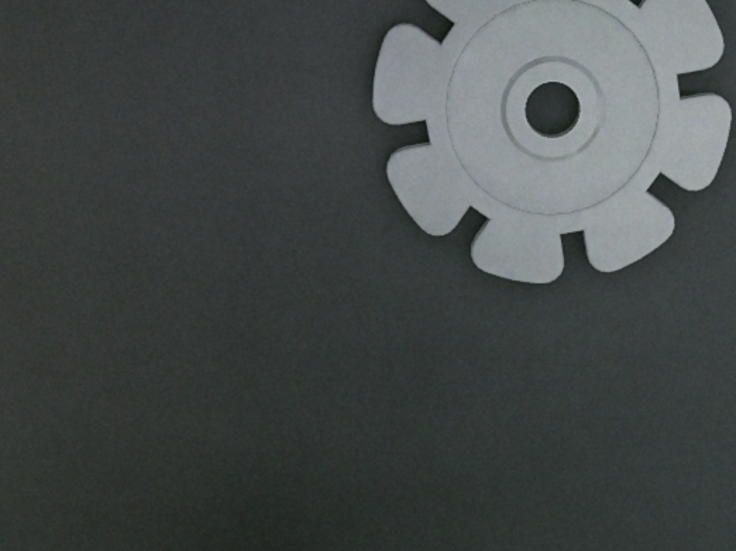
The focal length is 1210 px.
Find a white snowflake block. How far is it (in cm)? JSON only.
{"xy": [619, 214], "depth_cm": 11.3}
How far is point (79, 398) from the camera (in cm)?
12.1
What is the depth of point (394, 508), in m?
0.126
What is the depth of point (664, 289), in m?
0.118
